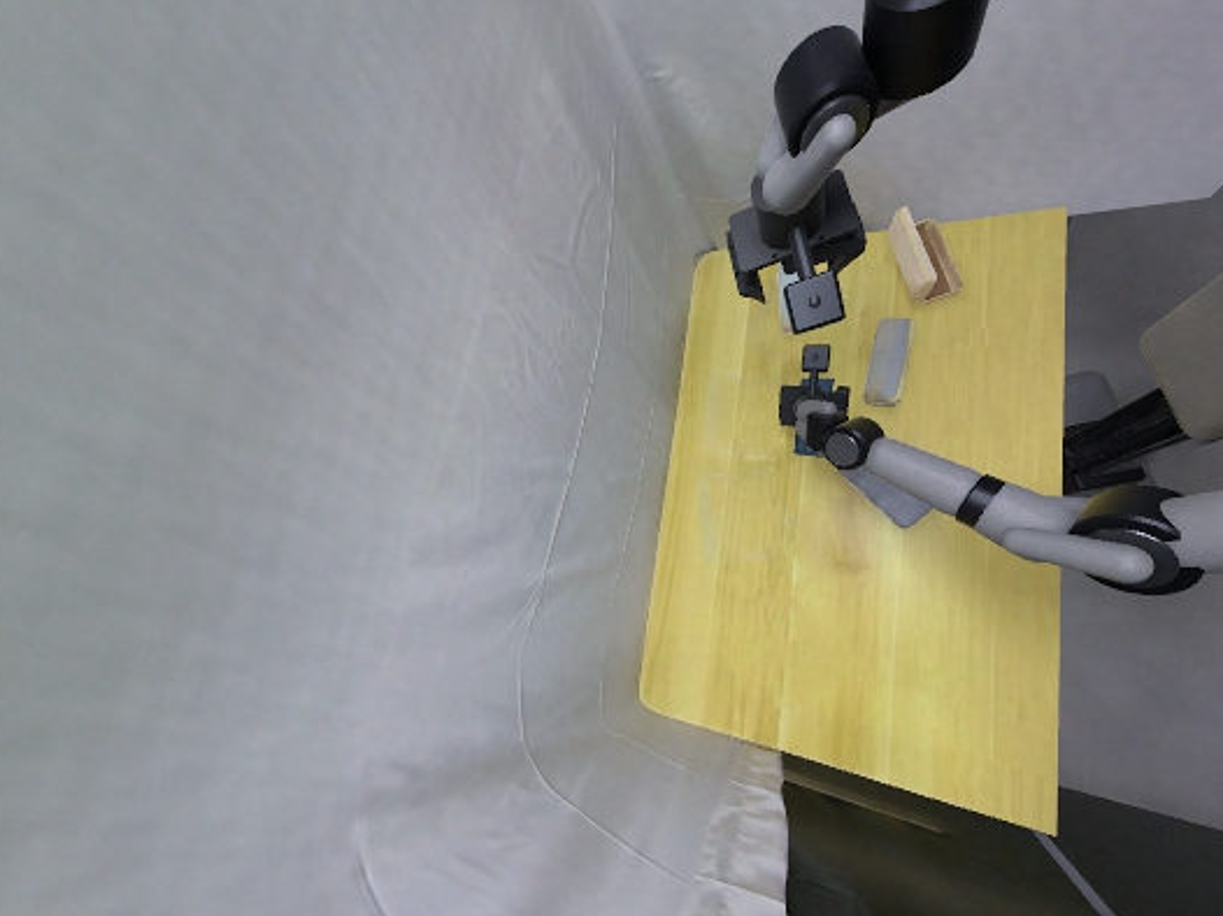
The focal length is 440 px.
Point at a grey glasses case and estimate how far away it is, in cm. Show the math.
Position in the image: (889, 338)
Opposite edges: (880, 406), (897, 318)
Size in the image = sqrt((897 - 880)**2 + (406 - 318)**2) = 90 px
Actual size ~ 16.5 cm
Depth = focal length * actual size / size in the image = 440 * 16.5 / 90 = 80.7 cm
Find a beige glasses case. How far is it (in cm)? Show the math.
Position in the image: (931, 252)
Opposite edges: (902, 206), (941, 299)
Size in the image = sqrt((941 - 902)**2 + (299 - 206)**2) = 101 px
Actual size ~ 18.1 cm
Depth = focal length * actual size / size in the image = 440 * 18.1 / 101 = 78.9 cm
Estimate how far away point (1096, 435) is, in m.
0.958
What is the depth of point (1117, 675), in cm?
115.6
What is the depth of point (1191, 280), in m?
1.254
